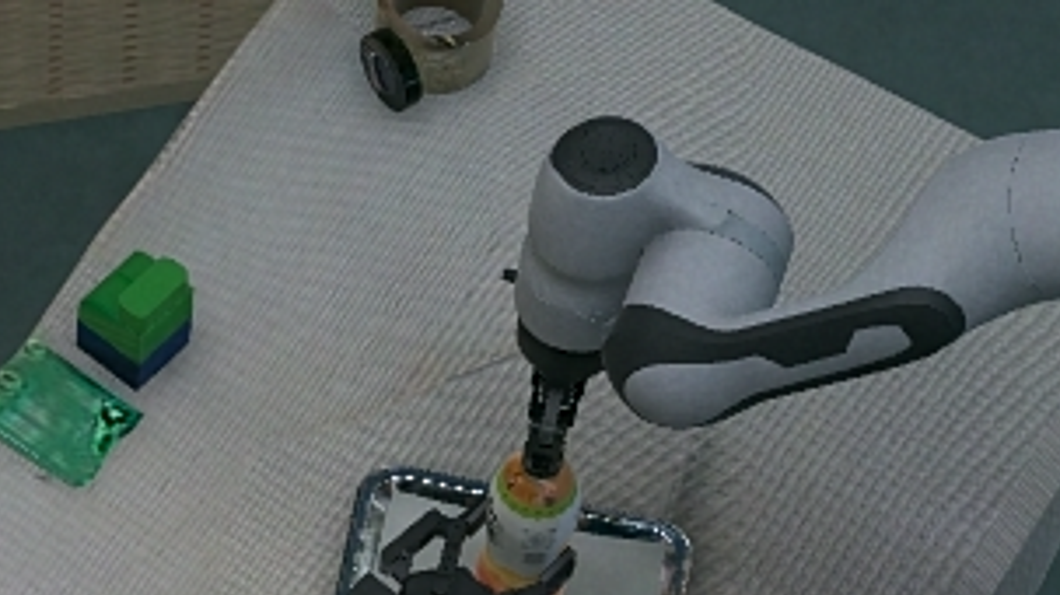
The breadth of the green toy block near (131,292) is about 9 centimetres.
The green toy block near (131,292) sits 412 centimetres from the camera.
